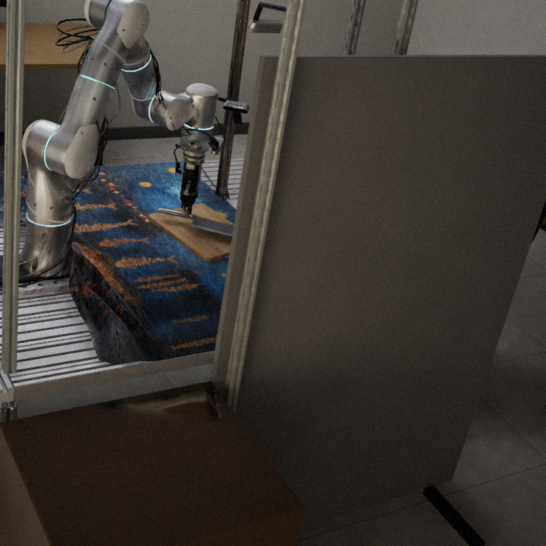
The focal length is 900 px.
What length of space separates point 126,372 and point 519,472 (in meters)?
1.747

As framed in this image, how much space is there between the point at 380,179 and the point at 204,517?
3.158 feet

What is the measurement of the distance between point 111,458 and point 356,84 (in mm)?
1048

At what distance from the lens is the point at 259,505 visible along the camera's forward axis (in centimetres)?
201.1

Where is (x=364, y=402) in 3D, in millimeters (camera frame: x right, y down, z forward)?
(281, 397, 2763)

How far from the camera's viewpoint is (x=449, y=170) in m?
2.441

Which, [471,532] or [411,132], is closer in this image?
[411,132]

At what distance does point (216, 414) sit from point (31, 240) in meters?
0.741

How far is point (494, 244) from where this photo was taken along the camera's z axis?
2.697m

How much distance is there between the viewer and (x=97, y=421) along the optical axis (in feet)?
7.121

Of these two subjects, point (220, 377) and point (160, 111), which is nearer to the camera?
point (220, 377)

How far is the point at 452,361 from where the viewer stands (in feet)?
9.480

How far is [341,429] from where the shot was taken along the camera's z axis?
2.774m

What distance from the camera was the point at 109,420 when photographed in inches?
85.93

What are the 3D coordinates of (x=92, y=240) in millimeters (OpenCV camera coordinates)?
(-570, -102, 2828)

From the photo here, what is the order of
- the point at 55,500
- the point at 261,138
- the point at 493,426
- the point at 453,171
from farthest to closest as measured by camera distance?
the point at 493,426
the point at 453,171
the point at 261,138
the point at 55,500

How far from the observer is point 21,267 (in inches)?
100.64
